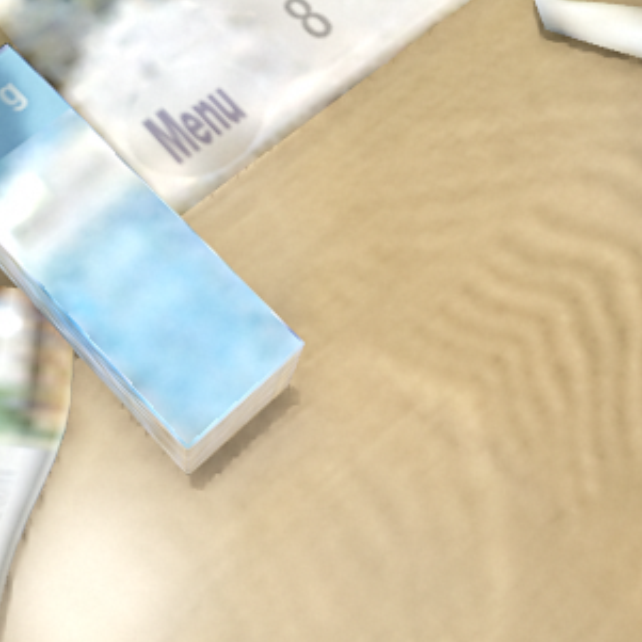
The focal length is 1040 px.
The z-distance from the camera to the small white tube at (7,376) is 10.6in.
The camera sees the spot at pixel (212,11) at a depth of 12.6in.
Seen from the camera, the spot at pixel (188,414) lies at a depth of 9.3in.
